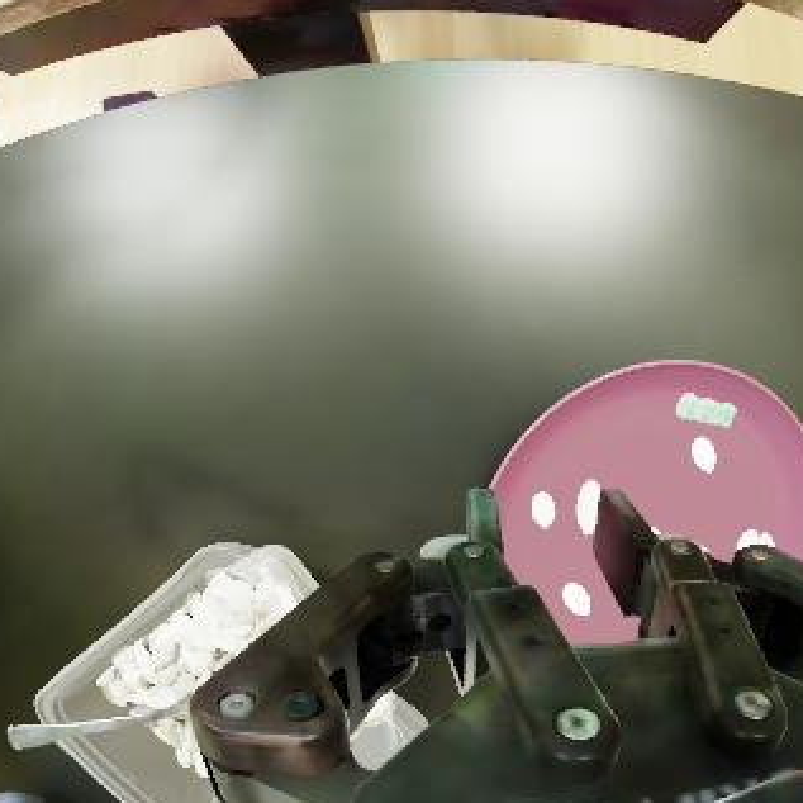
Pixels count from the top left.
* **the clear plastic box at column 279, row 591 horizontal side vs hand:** Left.
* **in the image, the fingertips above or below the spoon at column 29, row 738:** Above.
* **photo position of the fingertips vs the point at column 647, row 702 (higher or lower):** Higher.
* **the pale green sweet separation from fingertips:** 138 mm.
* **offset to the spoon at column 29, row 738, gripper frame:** Left: 249 mm, down: 134 mm, forward: 9 mm.
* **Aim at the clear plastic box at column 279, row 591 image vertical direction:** Down.
